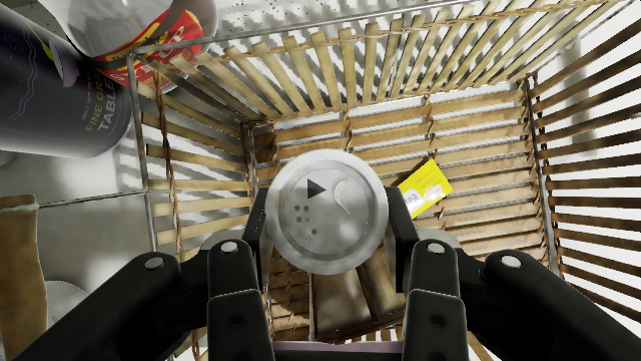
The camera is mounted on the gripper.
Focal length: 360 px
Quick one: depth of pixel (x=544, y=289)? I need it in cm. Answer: About 8.6 cm.
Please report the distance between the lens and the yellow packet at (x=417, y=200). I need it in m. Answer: I'd say 0.293 m.
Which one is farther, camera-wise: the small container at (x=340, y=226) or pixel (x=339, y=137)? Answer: Pixel (x=339, y=137) is further.
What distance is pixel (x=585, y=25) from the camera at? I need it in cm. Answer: 24.5 cm.
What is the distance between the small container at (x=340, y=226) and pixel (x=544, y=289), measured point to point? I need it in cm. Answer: Best guess: 6.0 cm.
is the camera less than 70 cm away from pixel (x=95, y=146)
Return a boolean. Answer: True
